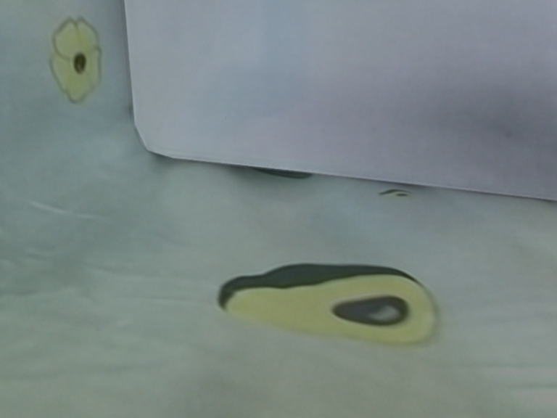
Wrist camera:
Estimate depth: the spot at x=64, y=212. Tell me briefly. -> Around 333 millimeters.
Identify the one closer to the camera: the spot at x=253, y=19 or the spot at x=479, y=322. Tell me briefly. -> The spot at x=479, y=322, it seems.
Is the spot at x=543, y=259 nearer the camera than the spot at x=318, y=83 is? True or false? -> true
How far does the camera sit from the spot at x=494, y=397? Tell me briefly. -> That's 195 millimeters.
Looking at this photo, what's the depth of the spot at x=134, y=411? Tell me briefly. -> That's 179 millimeters.
